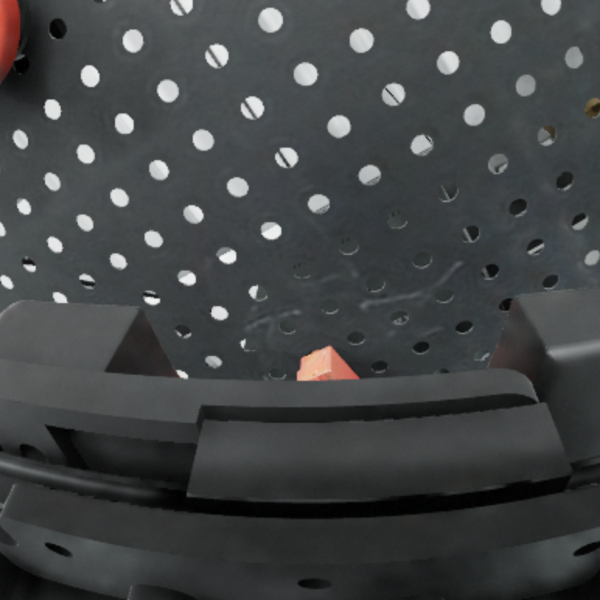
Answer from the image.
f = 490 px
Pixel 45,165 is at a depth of 0.128 metres.
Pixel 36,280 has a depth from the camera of 0.155 metres.
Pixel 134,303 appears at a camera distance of 0.157 metres.
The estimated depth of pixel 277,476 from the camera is 0.036 metres.
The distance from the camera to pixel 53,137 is 0.123 metres.
